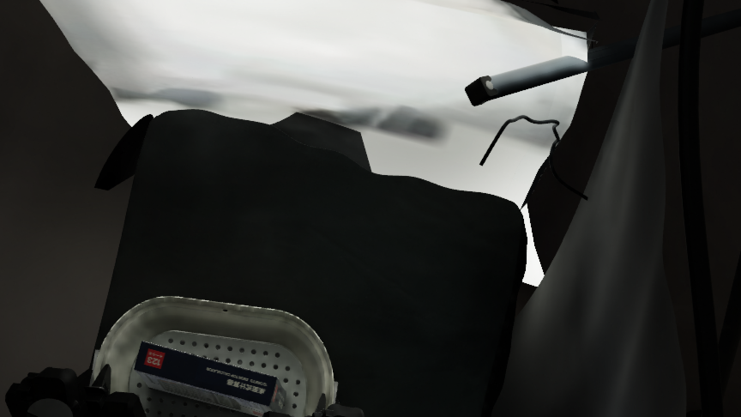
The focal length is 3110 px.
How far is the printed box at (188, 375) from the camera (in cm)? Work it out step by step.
Physical span: about 20.2 cm
Endpoints: (136, 361), (284, 401)
Apparent span = sqrt((284 - 136)^2 + (401 - 361)^2) = 153 px
Distance from the camera = focal length * physical span / apparent span = 3110 * 20.2 / 153 = 410.6 cm
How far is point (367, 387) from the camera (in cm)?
403.1
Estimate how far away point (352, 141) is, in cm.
417.9
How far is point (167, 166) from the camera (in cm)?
412.3
